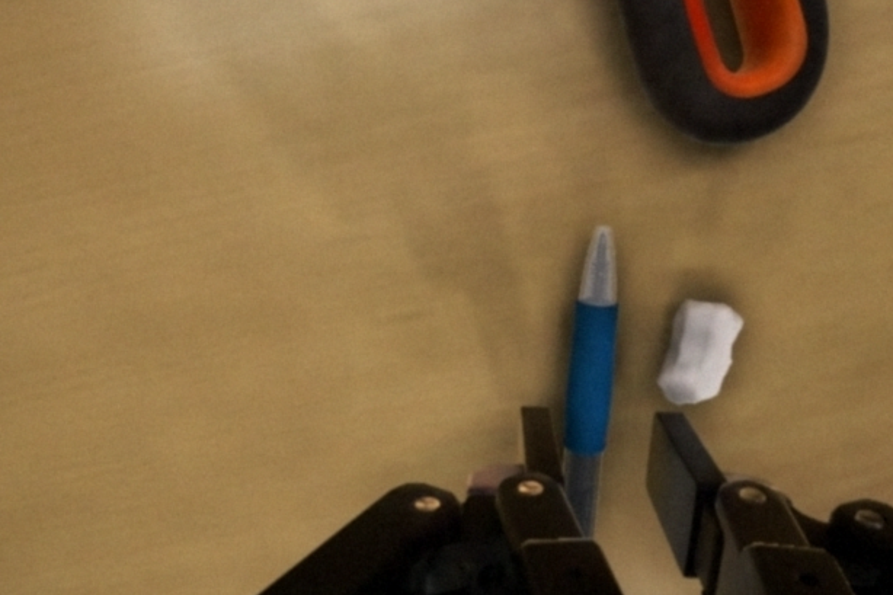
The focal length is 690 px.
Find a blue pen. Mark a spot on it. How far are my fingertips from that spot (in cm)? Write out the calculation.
Where the fingertips would meet: at (598, 444), depth ≈ 17.1 cm
Blue pen: at (582, 421), depth ≈ 17.1 cm
Forward = object depth − fingertip depth = 17.1 − 17.1 = 0.0 cm
Right of the fingertips ≈ -0.4 cm
Down from the fingertips ≈ -0.6 cm
Distance = √(forward² + right² + down²) = √(0.0² + (-0.4)² + (-0.6)²) = 0.7 cm
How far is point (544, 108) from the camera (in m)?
0.160
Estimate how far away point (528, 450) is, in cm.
14.3
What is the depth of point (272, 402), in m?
0.181
